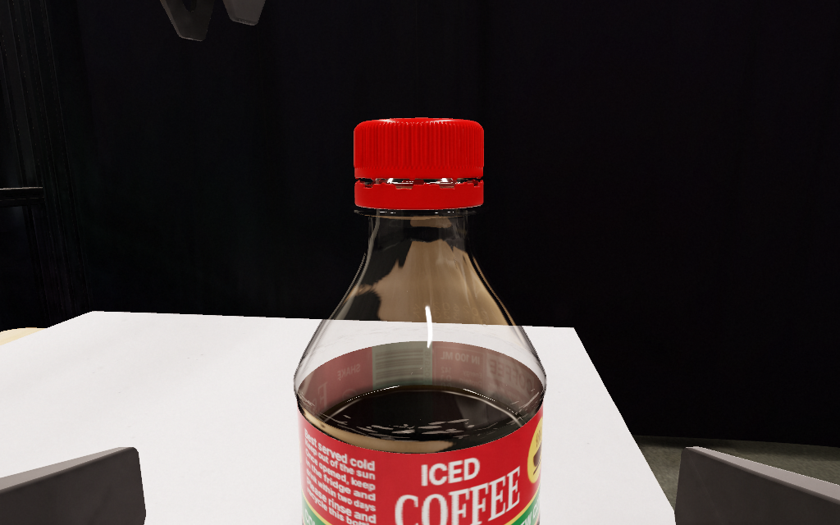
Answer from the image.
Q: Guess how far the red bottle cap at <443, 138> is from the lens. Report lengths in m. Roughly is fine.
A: 0.10 m, roughly.
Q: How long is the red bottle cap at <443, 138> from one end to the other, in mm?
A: It's 28 mm long.
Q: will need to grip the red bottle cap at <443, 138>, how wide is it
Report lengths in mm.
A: Just about 12 mm.
